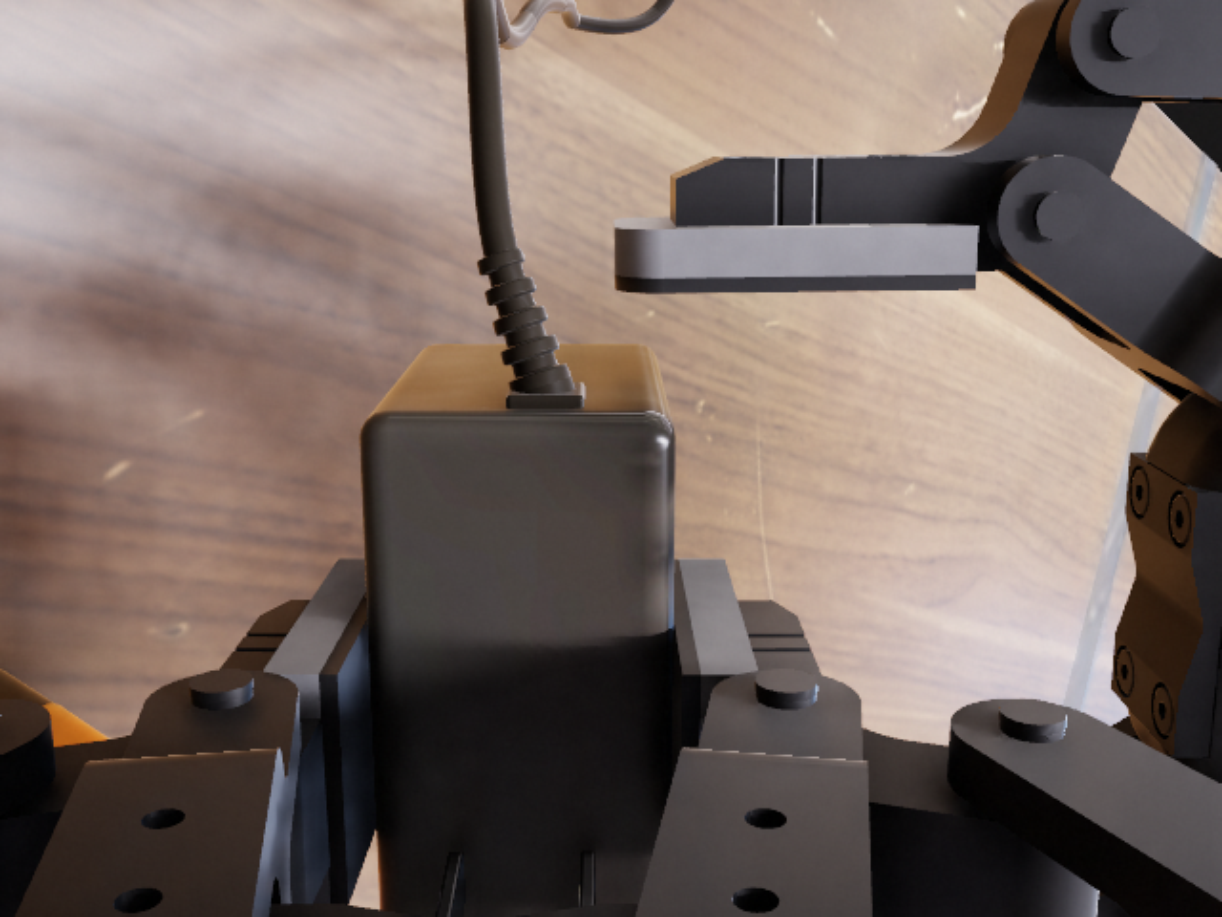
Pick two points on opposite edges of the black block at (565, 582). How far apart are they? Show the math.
True span ≈ 2.8 cm
Endpoints: (366, 582), (674, 582)
Span in pixels = 674 - 366 = 308 px
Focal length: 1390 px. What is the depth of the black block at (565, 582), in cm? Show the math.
Depth = focal length · true span / span in pixels = 1390 · 2.8 / 308 = 12.6 cm
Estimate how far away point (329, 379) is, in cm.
29.3
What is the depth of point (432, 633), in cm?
12.9
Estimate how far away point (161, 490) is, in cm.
27.0
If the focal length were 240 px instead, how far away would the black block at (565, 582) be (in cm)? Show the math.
Depth = focal length · true span / span in pixels = 240 · 2.8 / 308 = 2.2 cm
